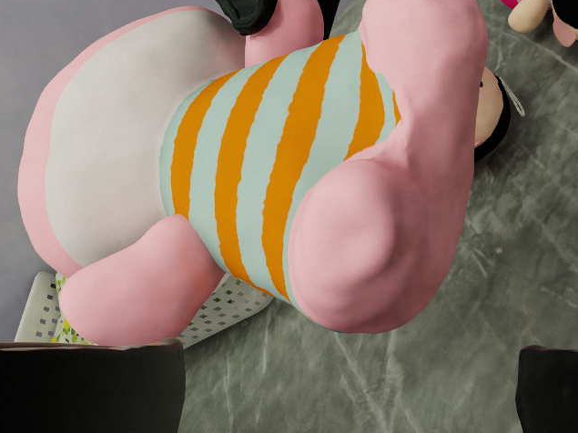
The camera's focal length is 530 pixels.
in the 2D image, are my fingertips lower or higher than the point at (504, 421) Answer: higher
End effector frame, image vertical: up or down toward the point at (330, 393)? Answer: down
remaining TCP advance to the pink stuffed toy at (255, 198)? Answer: 5.5 cm
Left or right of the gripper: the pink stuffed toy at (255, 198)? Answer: left
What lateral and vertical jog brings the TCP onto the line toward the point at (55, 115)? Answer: left by 8.7 cm, up by 0.9 cm
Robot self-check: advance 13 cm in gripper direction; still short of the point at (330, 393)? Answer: yes
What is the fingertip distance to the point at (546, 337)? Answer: 30.8 cm
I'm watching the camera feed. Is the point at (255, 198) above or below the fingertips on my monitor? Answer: above
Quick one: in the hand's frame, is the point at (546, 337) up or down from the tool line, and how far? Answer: down by 17.4 cm
